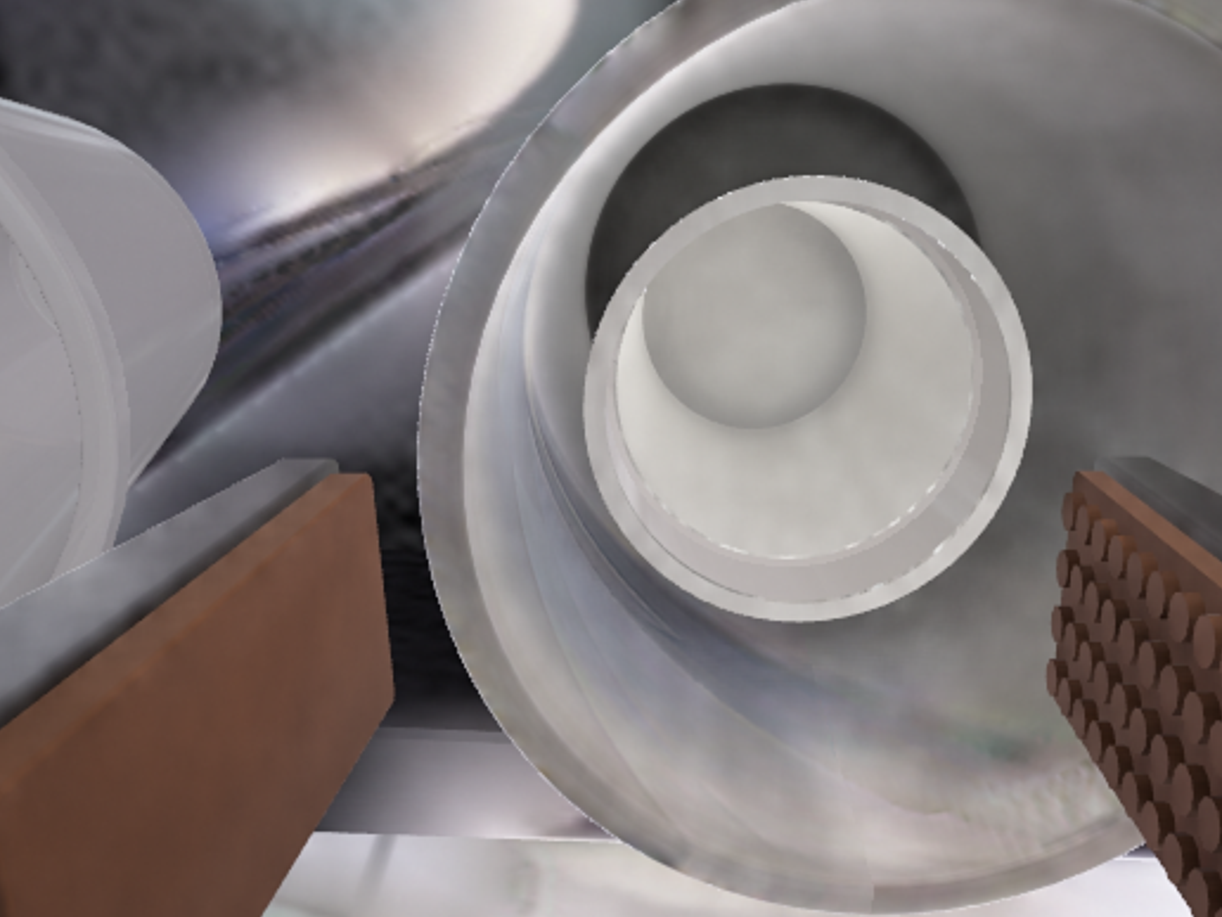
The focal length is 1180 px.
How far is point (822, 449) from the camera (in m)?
0.259
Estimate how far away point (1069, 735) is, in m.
0.175
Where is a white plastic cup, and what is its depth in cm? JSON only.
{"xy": [815, 406], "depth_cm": 28.1}
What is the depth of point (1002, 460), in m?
0.191
